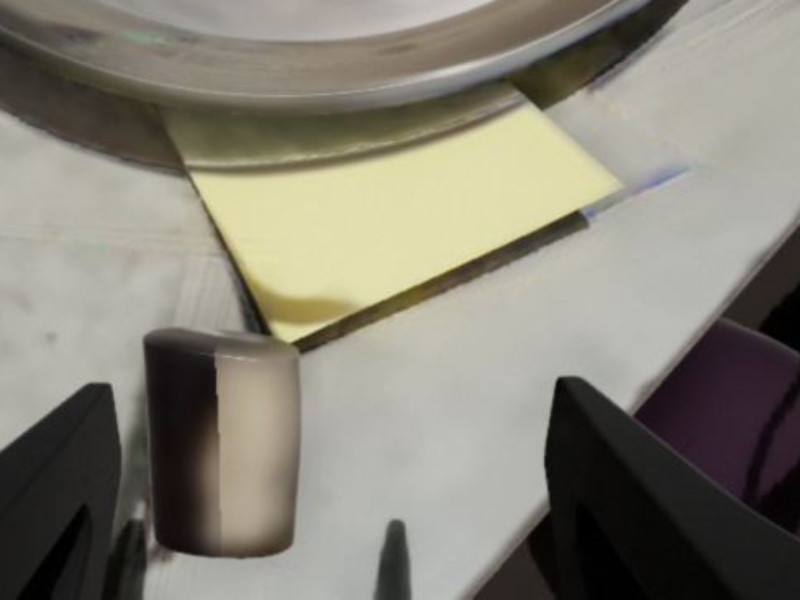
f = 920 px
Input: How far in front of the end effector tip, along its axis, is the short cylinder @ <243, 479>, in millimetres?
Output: 42 millimetres
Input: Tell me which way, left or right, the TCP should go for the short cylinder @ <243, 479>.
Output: Left
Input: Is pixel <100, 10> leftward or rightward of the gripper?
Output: Left
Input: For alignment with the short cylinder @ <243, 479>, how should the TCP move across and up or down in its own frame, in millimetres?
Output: 17 millimetres left and 56 millimetres down
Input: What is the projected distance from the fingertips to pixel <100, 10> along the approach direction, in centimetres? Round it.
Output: 11 centimetres
